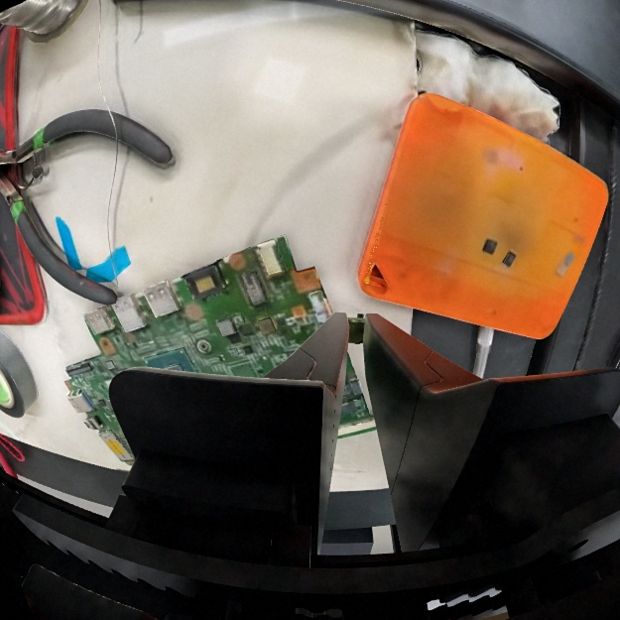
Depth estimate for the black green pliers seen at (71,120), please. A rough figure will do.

10 centimeters.

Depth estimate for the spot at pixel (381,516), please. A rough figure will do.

23 centimeters.

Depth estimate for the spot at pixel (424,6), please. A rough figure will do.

7 centimeters.

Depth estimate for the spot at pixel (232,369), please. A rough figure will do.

15 centimeters.

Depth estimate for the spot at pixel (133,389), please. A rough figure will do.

4 centimeters.

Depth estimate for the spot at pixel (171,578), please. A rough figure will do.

3 centimeters.

